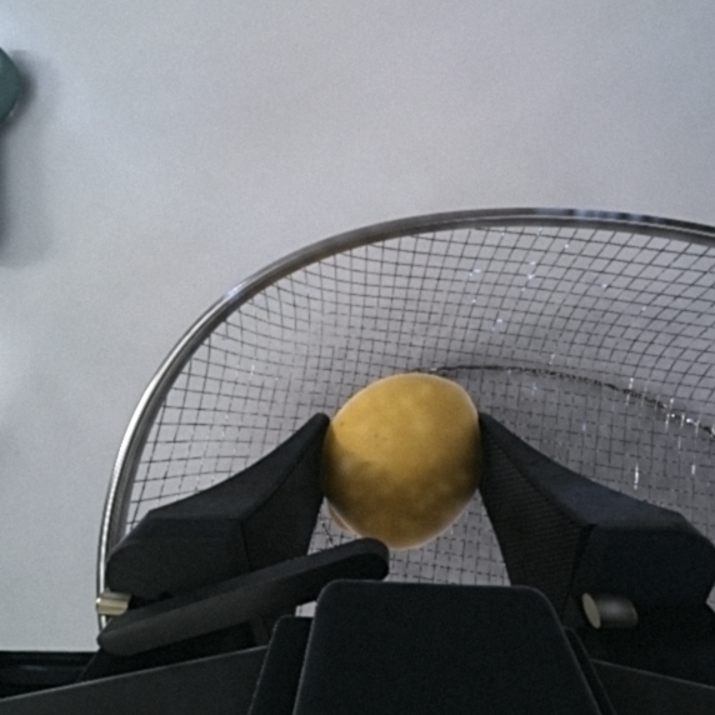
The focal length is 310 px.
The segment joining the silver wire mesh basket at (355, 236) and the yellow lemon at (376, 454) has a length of 73 mm.
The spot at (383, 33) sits 202 mm from the camera.
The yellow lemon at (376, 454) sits 93 mm from the camera.
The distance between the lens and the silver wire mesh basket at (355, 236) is 106 mm.
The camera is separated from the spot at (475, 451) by 98 mm.
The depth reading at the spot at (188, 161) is 205 mm.
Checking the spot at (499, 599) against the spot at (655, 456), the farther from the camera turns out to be the spot at (655, 456).
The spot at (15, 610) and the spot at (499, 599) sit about 252 mm from each other.
